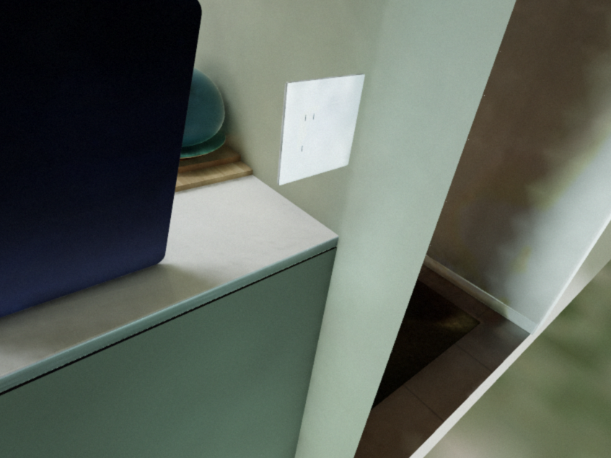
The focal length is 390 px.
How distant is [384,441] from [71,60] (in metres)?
1.36

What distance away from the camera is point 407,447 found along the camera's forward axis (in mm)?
1266

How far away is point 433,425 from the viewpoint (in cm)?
134.0

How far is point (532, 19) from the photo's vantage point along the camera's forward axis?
1.43 metres

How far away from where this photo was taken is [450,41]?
0.39 metres

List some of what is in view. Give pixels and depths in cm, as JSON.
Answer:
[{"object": "wooden board", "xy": [225, 174], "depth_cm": 69.6}]

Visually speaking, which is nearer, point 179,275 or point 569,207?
point 179,275

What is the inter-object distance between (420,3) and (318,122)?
155 mm

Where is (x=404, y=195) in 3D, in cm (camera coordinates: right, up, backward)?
(12.1, 4.2, -47.9)

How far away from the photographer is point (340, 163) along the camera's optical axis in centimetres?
50.7

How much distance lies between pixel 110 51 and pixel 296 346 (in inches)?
20.90

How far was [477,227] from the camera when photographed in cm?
181.5

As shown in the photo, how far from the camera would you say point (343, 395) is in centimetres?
71.0

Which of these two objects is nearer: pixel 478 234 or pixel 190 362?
pixel 190 362

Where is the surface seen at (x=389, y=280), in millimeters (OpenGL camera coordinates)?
(115, -72, -540)

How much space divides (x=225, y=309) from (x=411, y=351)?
127.0cm

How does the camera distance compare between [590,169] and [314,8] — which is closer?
[314,8]

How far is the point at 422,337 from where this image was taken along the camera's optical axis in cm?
165.3
